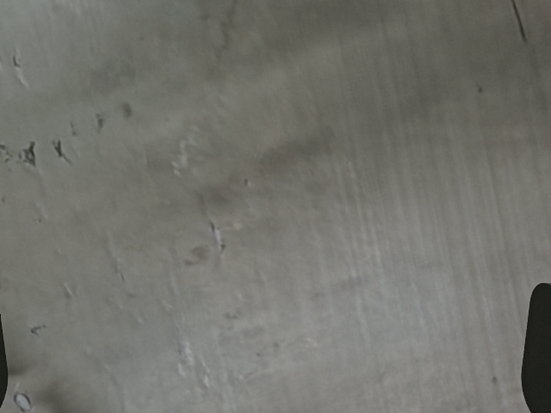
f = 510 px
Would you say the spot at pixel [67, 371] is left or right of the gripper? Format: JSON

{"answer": "left"}

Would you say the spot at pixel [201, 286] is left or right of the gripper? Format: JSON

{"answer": "left"}

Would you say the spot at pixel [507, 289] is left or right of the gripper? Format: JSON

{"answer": "right"}

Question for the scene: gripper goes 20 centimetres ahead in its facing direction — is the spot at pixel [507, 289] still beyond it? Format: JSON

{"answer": false}

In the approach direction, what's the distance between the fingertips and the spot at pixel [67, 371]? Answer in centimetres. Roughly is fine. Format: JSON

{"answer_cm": 13}

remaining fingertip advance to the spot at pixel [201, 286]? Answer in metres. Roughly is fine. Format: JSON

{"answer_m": 0.13}

